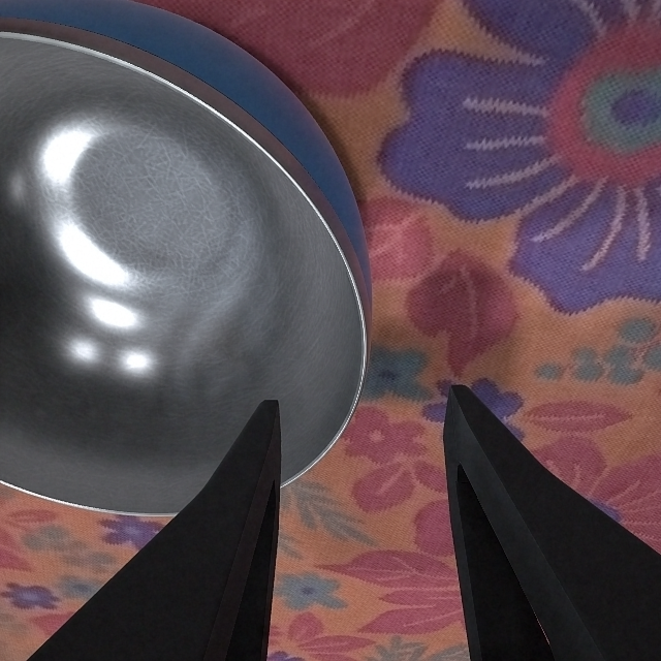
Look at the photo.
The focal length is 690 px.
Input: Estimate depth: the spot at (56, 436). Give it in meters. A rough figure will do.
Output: About 0.19 meters
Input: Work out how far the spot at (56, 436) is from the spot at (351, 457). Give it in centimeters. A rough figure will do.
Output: About 11 centimeters
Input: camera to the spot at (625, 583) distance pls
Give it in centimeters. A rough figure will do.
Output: About 7 centimeters
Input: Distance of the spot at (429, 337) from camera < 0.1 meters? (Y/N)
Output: N
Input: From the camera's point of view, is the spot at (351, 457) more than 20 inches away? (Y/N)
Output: N
